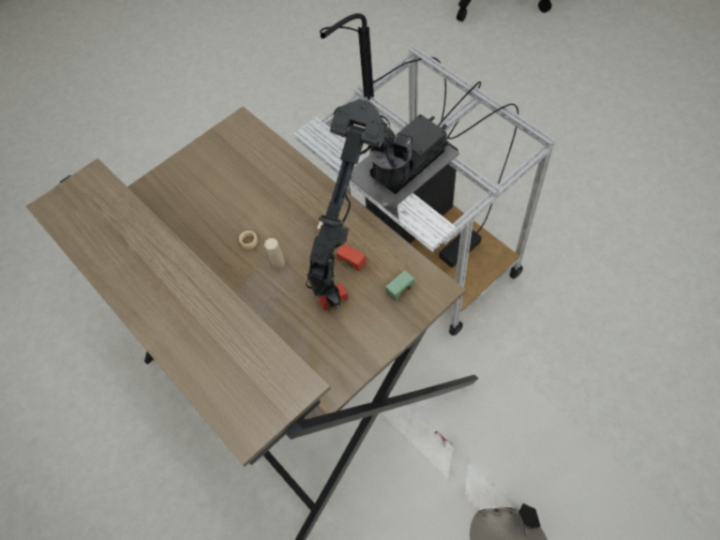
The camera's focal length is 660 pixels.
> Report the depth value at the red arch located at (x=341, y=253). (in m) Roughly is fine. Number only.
1.5
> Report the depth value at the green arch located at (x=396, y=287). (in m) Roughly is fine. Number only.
1.4
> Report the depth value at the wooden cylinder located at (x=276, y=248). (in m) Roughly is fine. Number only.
1.4
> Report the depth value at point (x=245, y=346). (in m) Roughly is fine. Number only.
1.3
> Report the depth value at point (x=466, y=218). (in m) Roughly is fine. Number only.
1.6
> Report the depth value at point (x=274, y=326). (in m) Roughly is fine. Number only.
1.4
